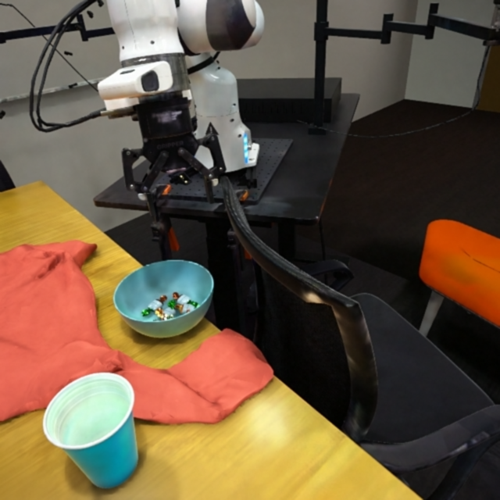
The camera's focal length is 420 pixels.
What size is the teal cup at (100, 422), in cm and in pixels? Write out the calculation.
Actual size ≈ 12.9 cm
Edges: (64, 387), (138, 459)
Size in pixels = √((138 - 64)² + (459 - 387)²) = 103 px
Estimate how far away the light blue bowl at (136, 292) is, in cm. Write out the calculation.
Actual size ≈ 17.1 cm
Edges: (113, 298), (211, 298)
Size in pixels = 211 - 113 = 98 px
Depth = focal length × actual size / size in pixels = 420 × 17.1 / 98 = 73.3 cm
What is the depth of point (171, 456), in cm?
53.1
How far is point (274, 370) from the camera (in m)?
0.941
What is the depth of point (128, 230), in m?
2.544
